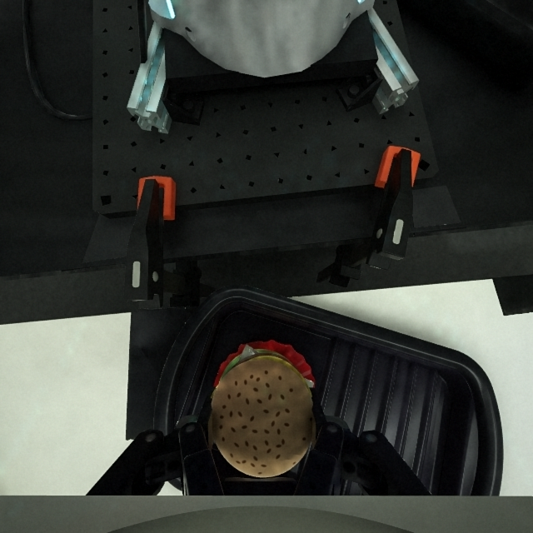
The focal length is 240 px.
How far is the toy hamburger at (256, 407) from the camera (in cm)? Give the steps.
Real size ≈ 6.0 cm
Endpoints: (211, 405), (312, 410)
Apparent size = √((312 − 211)² + (410 − 405)²) = 101 px
Depth = focal length × real size ÷ apparent size = 240 × 6.0 ÷ 101 = 14.3 cm
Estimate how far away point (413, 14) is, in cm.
25.0
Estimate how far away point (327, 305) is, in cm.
22.5
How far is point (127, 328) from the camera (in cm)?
22.2
